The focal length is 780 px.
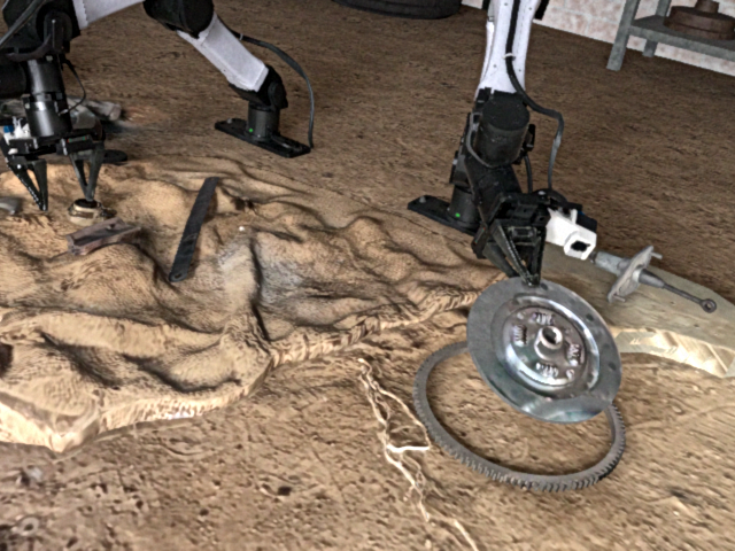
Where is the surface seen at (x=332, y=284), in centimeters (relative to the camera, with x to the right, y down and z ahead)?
(-5.0, 1.2, 113.2)

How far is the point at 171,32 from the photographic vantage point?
2226mm

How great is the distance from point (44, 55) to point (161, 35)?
4.022 ft

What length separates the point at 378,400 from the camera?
0.896 meters

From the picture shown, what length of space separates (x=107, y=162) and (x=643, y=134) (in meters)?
1.337

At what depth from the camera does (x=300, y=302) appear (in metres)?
1.047

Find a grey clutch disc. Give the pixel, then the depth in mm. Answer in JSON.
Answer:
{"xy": [558, 356], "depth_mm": 836}

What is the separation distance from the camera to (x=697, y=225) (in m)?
1.508

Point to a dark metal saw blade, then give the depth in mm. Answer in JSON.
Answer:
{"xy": [179, 256], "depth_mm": 1088}

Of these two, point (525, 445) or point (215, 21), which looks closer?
point (525, 445)

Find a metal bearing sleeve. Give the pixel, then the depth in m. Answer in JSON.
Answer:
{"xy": [79, 208], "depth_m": 1.123}

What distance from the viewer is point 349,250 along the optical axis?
3.923 ft

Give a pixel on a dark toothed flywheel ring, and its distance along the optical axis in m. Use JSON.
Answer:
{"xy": [420, 410], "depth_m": 0.879}

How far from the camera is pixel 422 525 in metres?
0.748

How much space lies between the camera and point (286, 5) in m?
2.798

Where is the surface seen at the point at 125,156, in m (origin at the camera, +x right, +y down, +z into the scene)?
(-0.424, -0.209, 1.379)

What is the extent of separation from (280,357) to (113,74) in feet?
3.810

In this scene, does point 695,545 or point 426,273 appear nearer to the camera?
point 695,545

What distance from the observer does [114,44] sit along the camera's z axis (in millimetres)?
2040

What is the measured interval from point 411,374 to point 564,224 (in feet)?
0.852

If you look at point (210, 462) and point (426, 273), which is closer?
point (210, 462)
